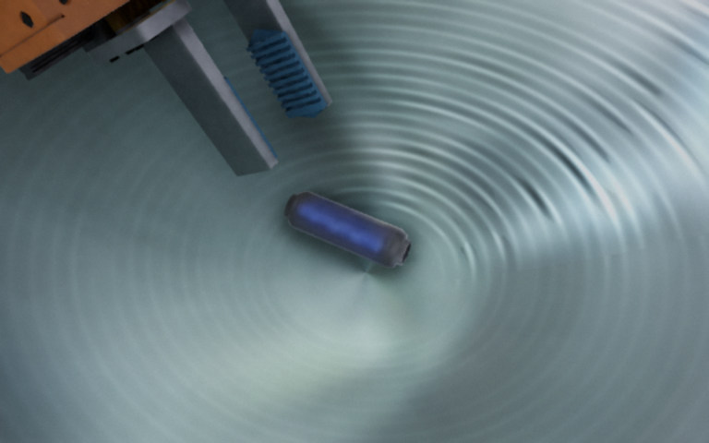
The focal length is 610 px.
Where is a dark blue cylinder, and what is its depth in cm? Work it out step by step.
Pixel: (324, 219)
Opposite edges: (287, 202), (407, 254)
Apparent span = √((407 - 287)² + (254 - 202)²) = 131 px
True span ≈ 6.9 cm
Distance from the camera = focal length × true span / apparent span = 610 × 6.9 / 131 = 32.1 cm
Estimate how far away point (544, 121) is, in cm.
33.8
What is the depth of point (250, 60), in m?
0.358
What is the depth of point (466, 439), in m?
0.221
